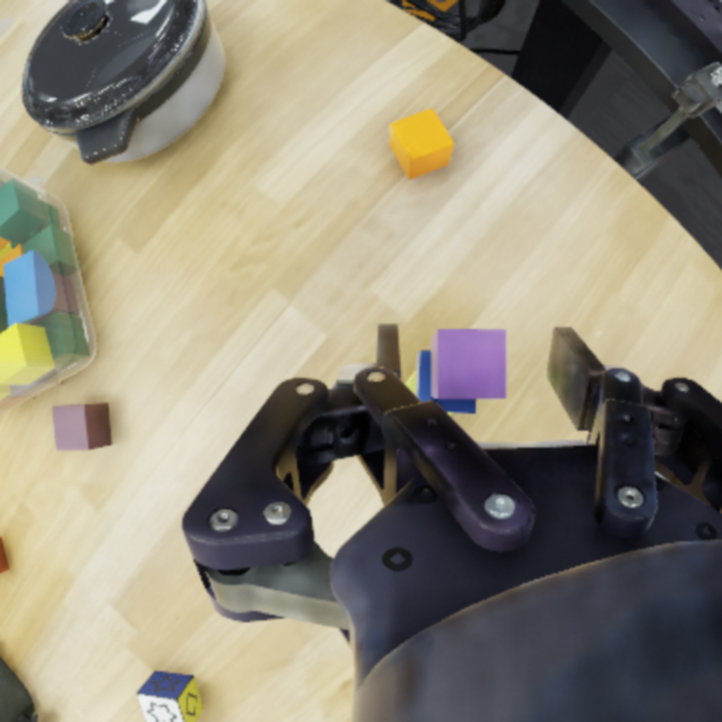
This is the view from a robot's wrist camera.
**Are the gripper fingertips closer than 30 cm to the maroon cube seen at (93,427)? Yes or no?**
Yes

**Calculate the tool-frame translation, excluding approach, that aligns the gripper with the orange cube seen at (422,153). Give it in cm. Roughly is fine. Reply in plain English.**
2 cm to the left and 6 cm up to line up with the orange cube seen at (422,153).

**The black pot lid left of the gripper? Yes or no?**
Yes

**If the end effector travels 4.8 cm straight along where it's pointed, does it stop short of the orange cube seen at (422,153)? Yes or no?**
Yes

